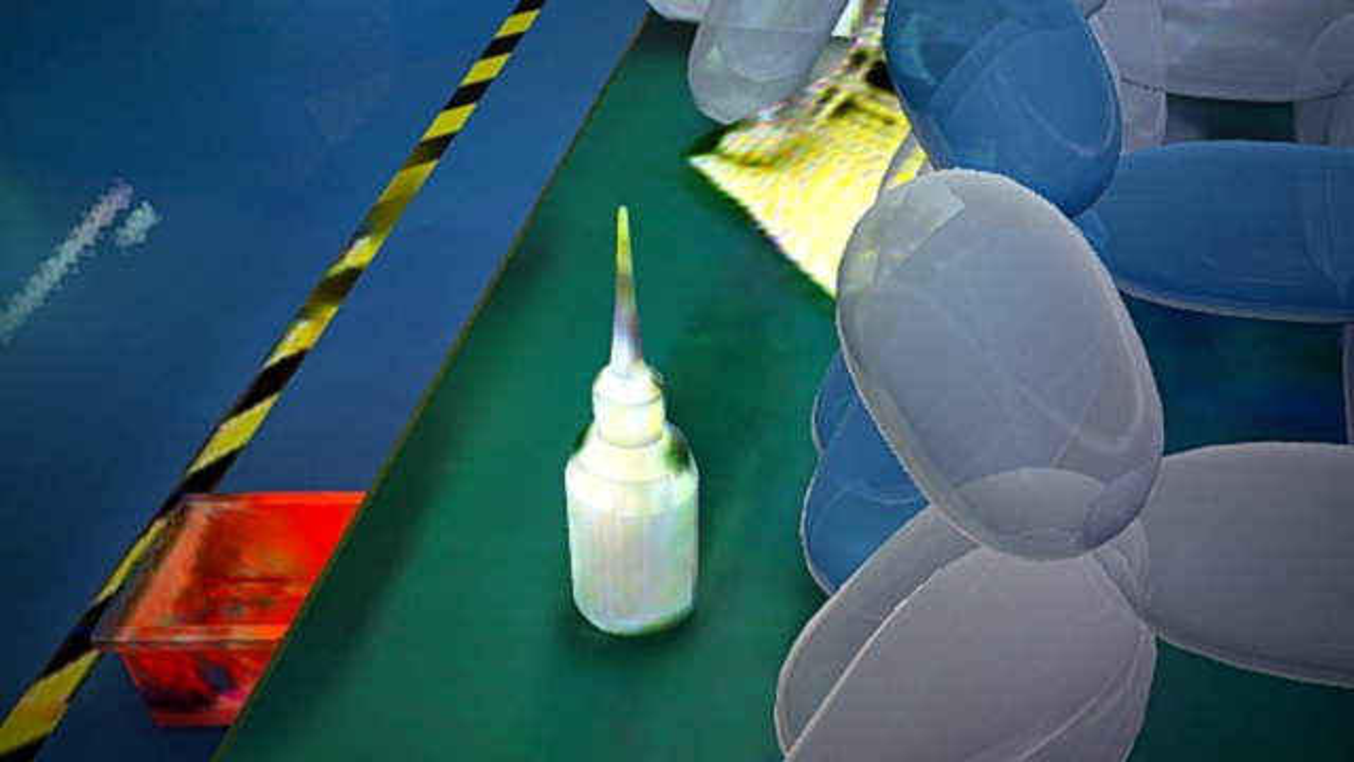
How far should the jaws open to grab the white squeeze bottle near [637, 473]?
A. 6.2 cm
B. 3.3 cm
B. 3.3 cm
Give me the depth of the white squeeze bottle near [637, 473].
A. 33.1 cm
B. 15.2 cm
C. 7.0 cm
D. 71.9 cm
A. 33.1 cm
